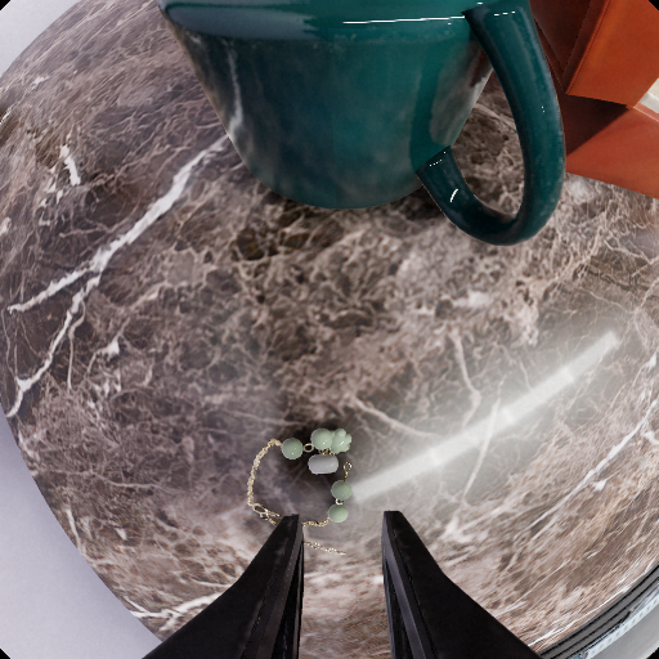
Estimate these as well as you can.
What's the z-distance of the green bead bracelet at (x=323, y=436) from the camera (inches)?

About 4.1 inches.

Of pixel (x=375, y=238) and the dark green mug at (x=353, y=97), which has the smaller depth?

The closer one is the dark green mug at (x=353, y=97).

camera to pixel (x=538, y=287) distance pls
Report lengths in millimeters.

It's roughly 107 millimeters from the lens.

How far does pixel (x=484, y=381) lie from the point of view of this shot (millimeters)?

Maybe 110 millimeters.

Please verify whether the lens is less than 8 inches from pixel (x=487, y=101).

yes

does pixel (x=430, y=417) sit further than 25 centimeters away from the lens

no

